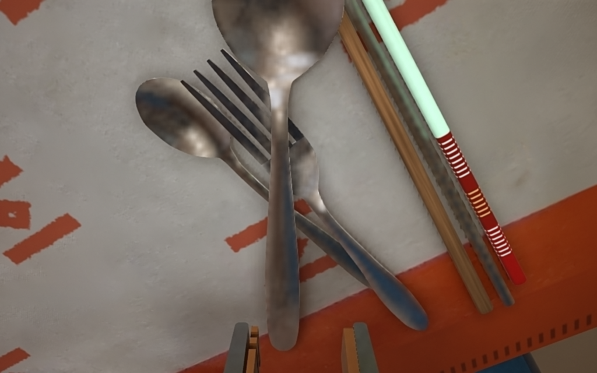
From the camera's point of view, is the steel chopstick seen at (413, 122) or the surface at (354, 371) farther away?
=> Farther: the steel chopstick seen at (413, 122)
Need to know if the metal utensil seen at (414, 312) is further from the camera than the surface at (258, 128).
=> yes
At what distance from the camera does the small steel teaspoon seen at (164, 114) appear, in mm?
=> About 159 millimetres.
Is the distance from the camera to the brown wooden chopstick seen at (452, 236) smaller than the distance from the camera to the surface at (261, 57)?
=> no
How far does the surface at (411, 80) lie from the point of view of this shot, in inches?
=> 6.0 inches from the camera.
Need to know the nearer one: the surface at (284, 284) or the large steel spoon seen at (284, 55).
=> Should be the large steel spoon seen at (284, 55).
